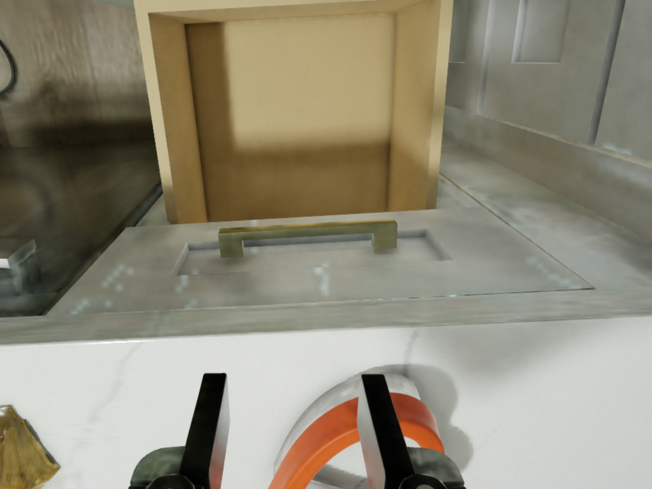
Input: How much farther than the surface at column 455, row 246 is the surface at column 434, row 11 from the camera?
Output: 88 mm
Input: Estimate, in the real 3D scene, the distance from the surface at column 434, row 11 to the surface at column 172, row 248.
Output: 352 mm
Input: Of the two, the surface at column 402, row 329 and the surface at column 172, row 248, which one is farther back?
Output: the surface at column 172, row 248
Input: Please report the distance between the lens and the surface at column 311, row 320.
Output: 257 mm
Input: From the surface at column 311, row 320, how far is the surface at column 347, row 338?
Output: 22 mm
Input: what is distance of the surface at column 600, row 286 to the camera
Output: 362 mm
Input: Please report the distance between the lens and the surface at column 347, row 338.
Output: 251 mm
